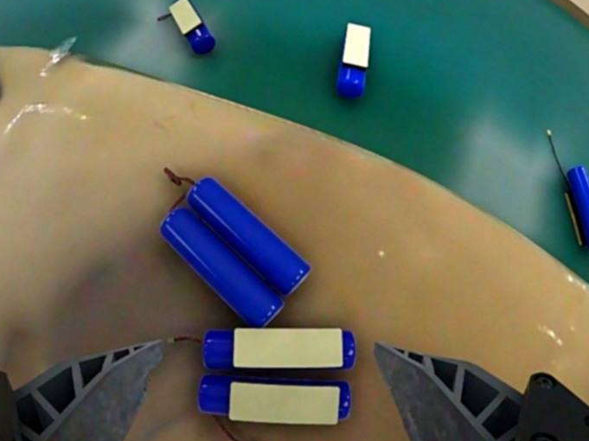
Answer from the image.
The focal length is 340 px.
<question>Quick one: depth of the surface at 193,207 (centimeters)? A rough figure will do.</question>
<answer>15 cm</answer>
<question>How far ahead of the fingertips, along the approach axis, is the blue battery @ 585,207 (centimeters)? A rough figure will do.</question>
<answer>7 cm</answer>
<question>Give me the fingertip distance to the surface at 460,26. Use centimeters. A rough figure will do.</question>
<answer>32 cm</answer>
<question>State the lateral offset of the blue battery @ 585,207 with respect to the gripper tips. Use centimeters. A rough figure will do.</question>
<answer>23 cm right</answer>
<question>How far ahead of the fingertips, along the approach axis, is the surface at 329,58 (centimeters)? A rough figure will do.</question>
<answer>13 cm</answer>
<question>I need to point straight at the surface at 329,58. How much left/right, how much up/down (centimeters)? A rough figure will do.</question>
<answer>4 cm right, 15 cm up</answer>
<question>left or right of the jaws: the surface at 193,207</question>
<answer>left</answer>
